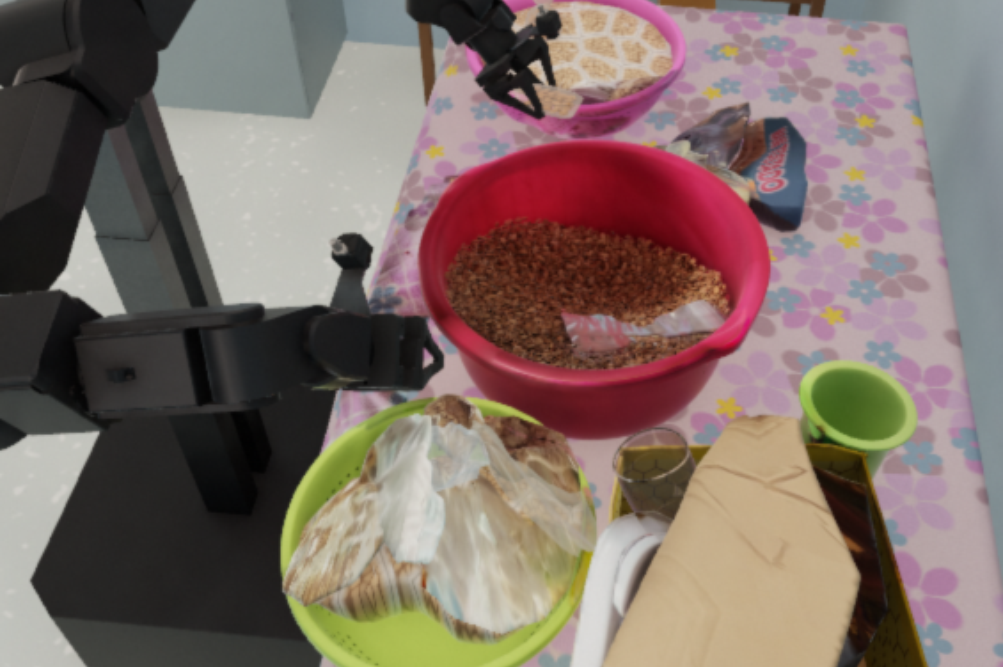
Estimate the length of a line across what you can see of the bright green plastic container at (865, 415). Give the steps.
True size: about 12.9 cm
Edge pixels: (800, 383), (906, 441)
Size in pixels = sqrt((906 - 800)^2 + (441 - 383)^2) = 121 px
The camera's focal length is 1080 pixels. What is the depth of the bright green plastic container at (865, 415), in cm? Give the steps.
Depth = focal length * true size / size in pixels = 1080 * 12.9 / 121 = 115.1 cm
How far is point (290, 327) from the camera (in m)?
0.851
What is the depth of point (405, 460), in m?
1.083
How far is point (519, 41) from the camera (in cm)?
145.1
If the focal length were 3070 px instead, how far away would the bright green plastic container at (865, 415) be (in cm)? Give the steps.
Depth = focal length * true size / size in pixels = 3070 * 12.9 / 121 = 327.3 cm
